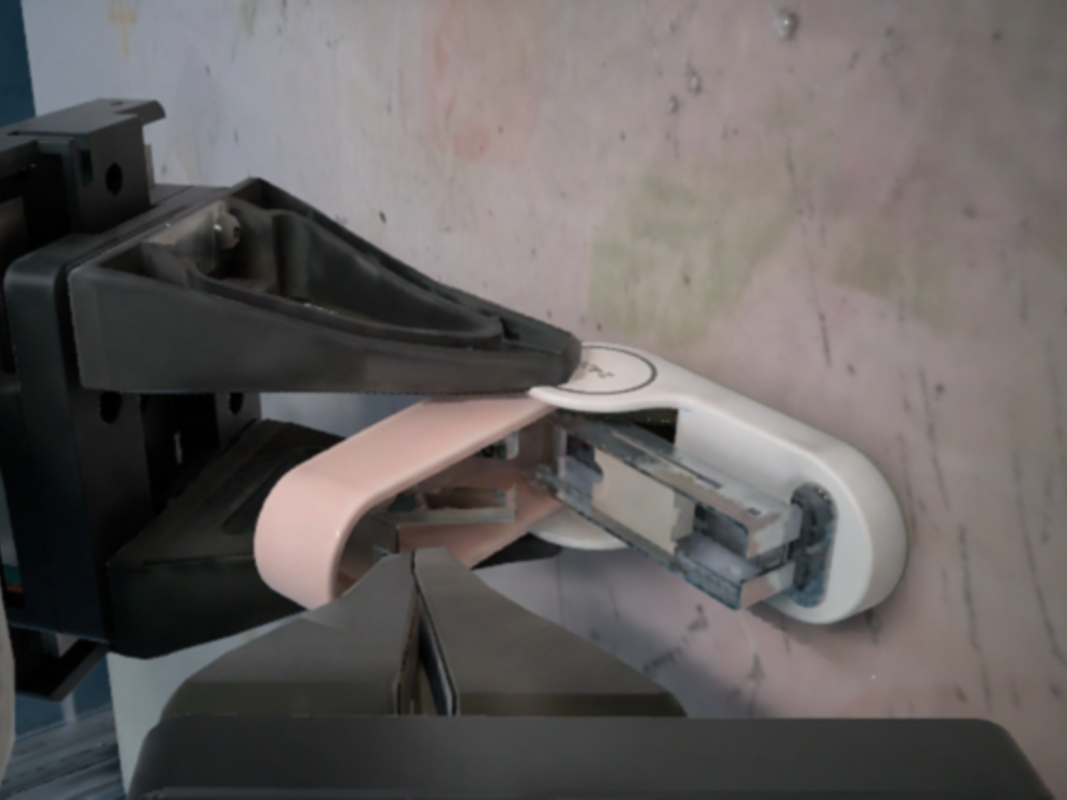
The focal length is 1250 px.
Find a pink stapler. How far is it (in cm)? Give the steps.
Location: (408, 482)
Edges: (287, 472), (894, 488)
Size in pixels = sqrt((894 - 287)^2 + (488 - 472)^2) = 607 px
True size ≈ 8.5 cm
Distance = focal length * true size / size in pixels = 1250 * 8.5 / 607 = 17.5 cm
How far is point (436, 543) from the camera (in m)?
0.197
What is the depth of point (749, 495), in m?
0.179
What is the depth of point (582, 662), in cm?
11.5
